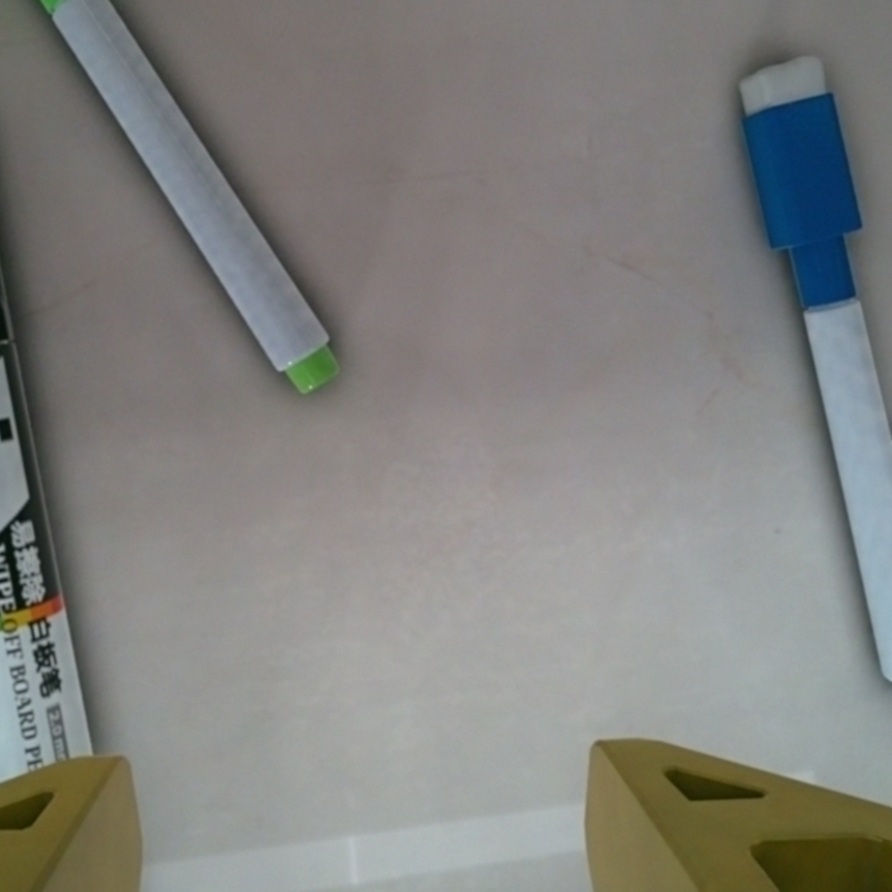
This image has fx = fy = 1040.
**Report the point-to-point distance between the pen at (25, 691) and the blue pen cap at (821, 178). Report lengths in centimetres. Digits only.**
15.5

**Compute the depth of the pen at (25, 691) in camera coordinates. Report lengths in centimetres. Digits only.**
16.1

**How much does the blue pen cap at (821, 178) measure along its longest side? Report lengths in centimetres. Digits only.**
4.2

